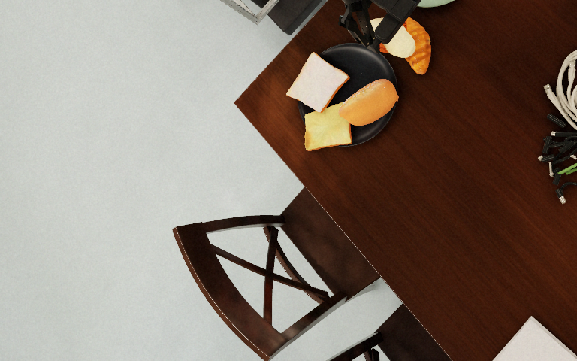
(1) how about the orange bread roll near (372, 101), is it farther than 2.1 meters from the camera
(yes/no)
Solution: No
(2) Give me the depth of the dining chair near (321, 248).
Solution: The camera is 1.77 meters from the dining chair near (321, 248).
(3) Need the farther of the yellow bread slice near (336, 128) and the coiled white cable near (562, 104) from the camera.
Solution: The yellow bread slice is the more distant one.
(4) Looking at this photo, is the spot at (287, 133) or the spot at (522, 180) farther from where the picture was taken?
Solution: My answer is the spot at (287, 133).
